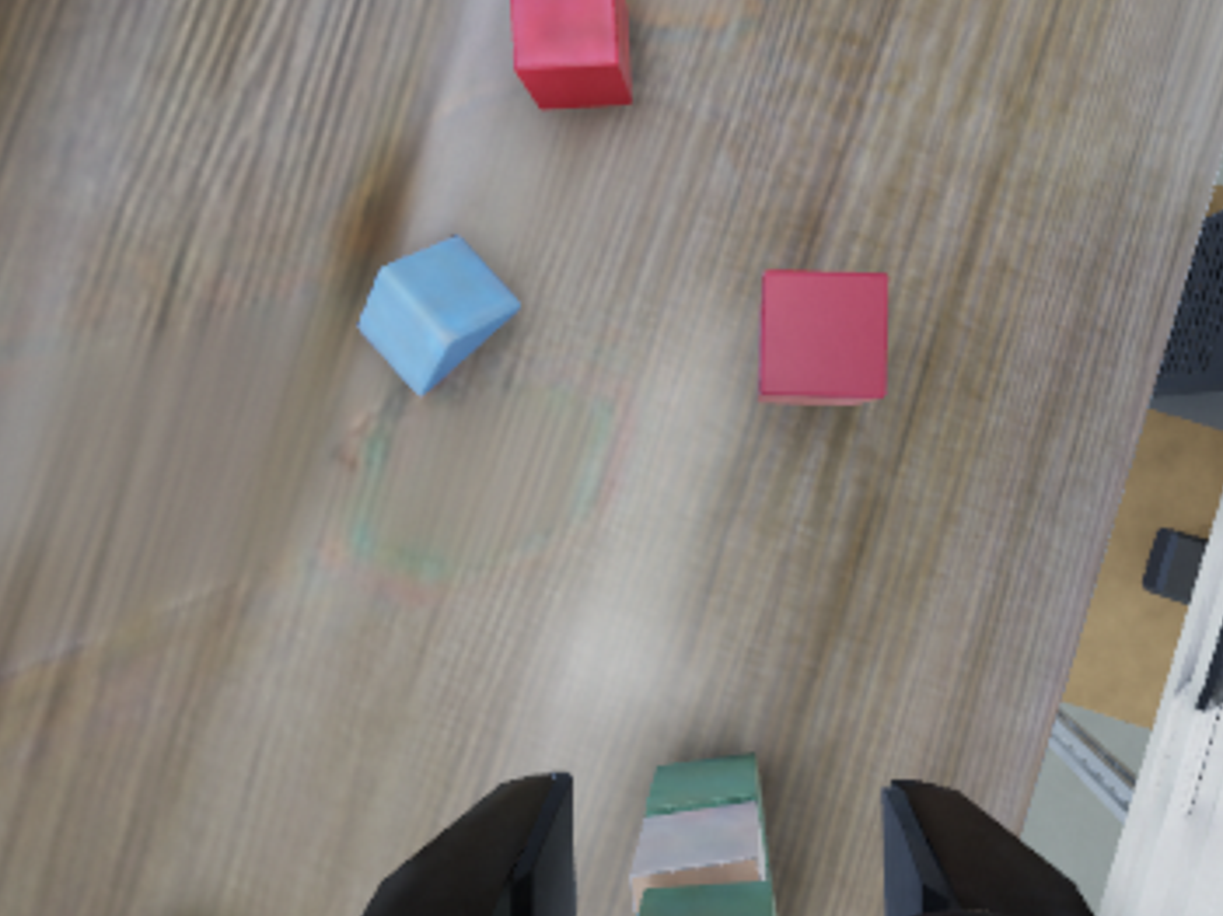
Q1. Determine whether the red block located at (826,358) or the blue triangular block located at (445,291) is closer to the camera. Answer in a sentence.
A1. The red block is closer.

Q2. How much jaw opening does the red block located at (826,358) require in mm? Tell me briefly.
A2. 30 millimeters or so.

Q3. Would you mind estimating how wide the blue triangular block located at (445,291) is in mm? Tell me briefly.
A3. Around 41 millimeters across.

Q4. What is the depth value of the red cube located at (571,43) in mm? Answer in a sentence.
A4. It's roughly 233 millimeters from the lens.

